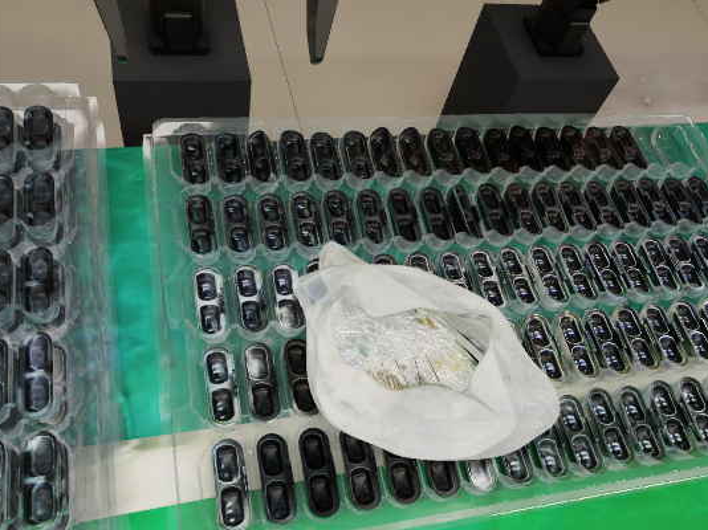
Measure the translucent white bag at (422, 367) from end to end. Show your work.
Real size ≈ 19.6 cm
Opposite edges: (306, 319), (554, 422)
Apparent size = √((554 - 306)² + (422 - 319)²) = 269 px
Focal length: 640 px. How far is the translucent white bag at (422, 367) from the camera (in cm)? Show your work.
Distance from the camera = focal length × real size / apparent size = 640 × 19.6 / 269 = 46.6 cm
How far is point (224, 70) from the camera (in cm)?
67.9
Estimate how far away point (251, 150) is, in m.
0.613
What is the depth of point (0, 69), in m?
1.618
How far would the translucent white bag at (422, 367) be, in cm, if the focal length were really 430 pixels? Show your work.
Distance from the camera = focal length × real size / apparent size = 430 × 19.6 / 269 = 31.3 cm
